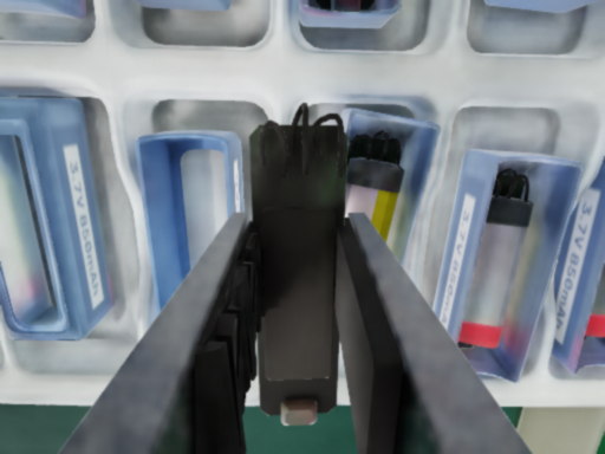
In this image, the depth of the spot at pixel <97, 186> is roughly 5.3 in.
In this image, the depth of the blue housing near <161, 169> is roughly 4.8 in.
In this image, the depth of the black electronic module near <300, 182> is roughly 2.9 in.
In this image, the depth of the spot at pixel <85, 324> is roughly 5.0 in.
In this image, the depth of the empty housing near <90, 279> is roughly 5.1 in.
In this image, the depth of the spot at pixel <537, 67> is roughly 4.2 in.
